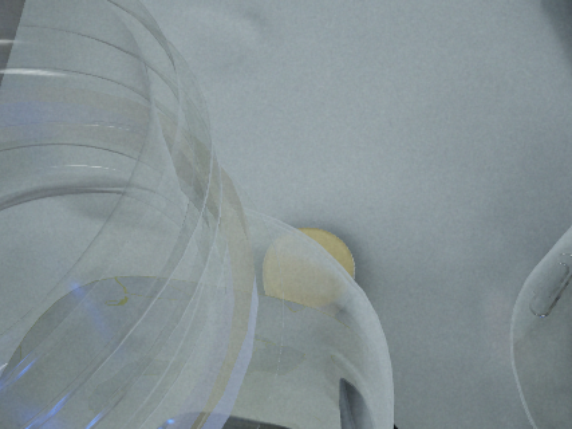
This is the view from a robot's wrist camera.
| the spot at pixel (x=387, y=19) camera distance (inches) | 10.4 |
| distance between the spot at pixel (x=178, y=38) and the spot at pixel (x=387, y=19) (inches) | 3.8 |
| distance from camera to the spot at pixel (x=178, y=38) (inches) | 10.1 |
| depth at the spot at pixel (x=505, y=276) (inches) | 7.8 |
